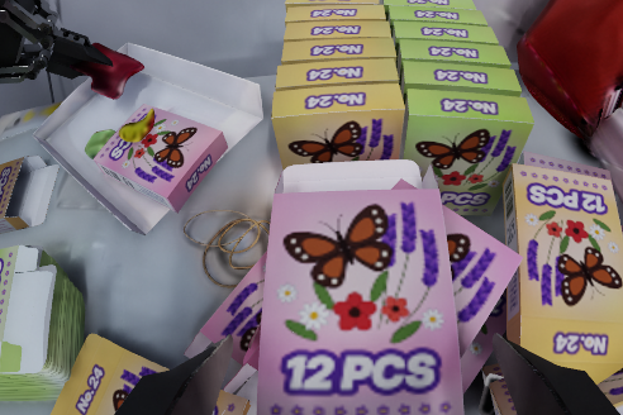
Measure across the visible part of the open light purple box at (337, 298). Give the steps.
True size ~ 6.4 cm
Edge pixels: (263, 301), (453, 295)
Size in the image = sqrt((453 - 263)**2 + (301 - 295)**2) = 190 px
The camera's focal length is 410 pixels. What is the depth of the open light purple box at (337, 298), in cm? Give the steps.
Distance from the camera = focal length * true size / size in the image = 410 * 6.4 / 190 = 13.8 cm
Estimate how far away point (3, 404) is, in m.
0.183
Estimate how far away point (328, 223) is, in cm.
14.8
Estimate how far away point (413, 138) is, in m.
0.203
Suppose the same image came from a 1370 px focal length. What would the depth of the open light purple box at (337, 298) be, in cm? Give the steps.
Distance from the camera = focal length * true size / size in the image = 1370 * 6.4 / 190 = 46.1 cm
